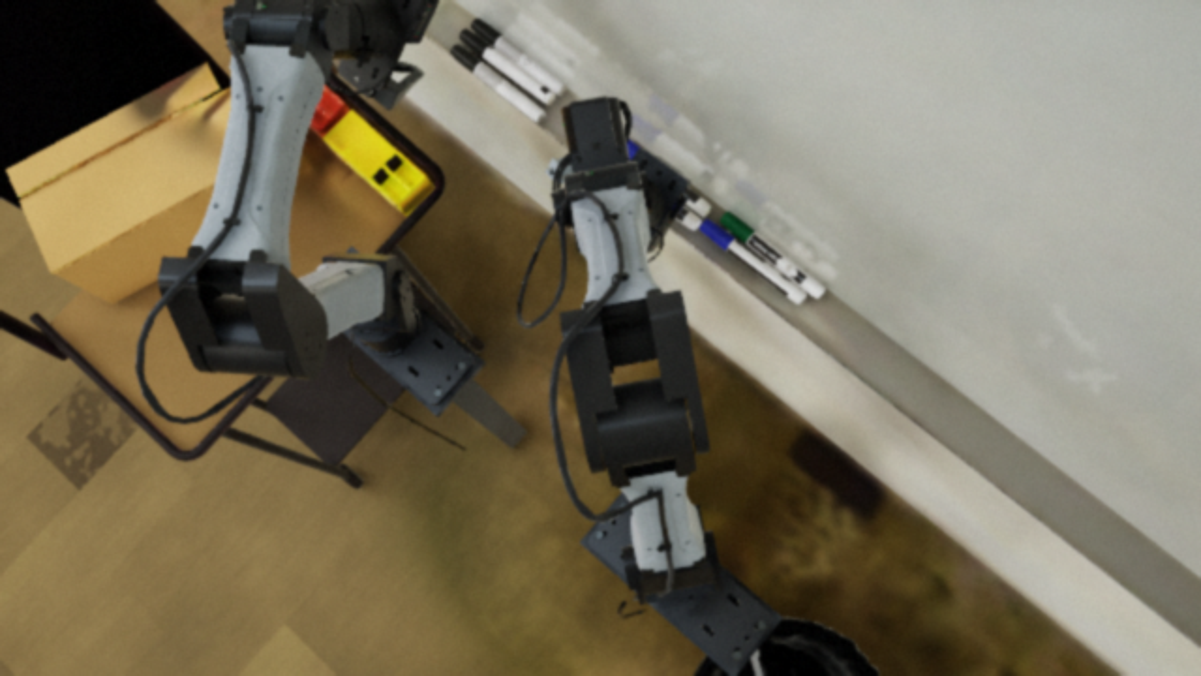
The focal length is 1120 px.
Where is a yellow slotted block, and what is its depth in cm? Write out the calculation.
Location: (413, 184)
Edges: (336, 124), (421, 201)
Apparent size = sqrt((421 - 336)**2 + (201 - 124)**2) = 115 px
Actual size ~ 14.3 cm
Distance = focal length * actual size / apparent size = 1120 * 14.3 / 115 = 139.3 cm
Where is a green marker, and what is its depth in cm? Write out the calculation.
Location: (770, 254)
Edges: (749, 236), (821, 294)
Apparent size = sqrt((821 - 749)**2 + (294 - 236)**2) = 92 px
Actual size ~ 10.1 cm
Distance = focal length * actual size / apparent size = 1120 * 10.1 / 92 = 123.0 cm
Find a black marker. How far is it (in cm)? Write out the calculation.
Location: (545, 77)
Edges: (497, 40), (564, 91)
Apparent size = sqrt((564 - 497)**2 + (91 - 40)**2) = 84 px
Actual size ~ 10.2 cm
Distance = focal length * actual size / apparent size = 1120 * 10.2 / 84 = 136.0 cm
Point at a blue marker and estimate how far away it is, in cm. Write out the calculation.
Location: (744, 252)
Edges: (730, 244), (802, 299)
Apparent size = sqrt((802 - 730)**2 + (299 - 244)**2) = 91 px
Actual size ~ 10.0 cm
Distance = focal length * actual size / apparent size = 1120 * 10.0 / 91 = 123.1 cm
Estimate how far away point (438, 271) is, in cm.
212.2
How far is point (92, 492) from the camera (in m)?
2.081
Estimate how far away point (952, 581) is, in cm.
191.4
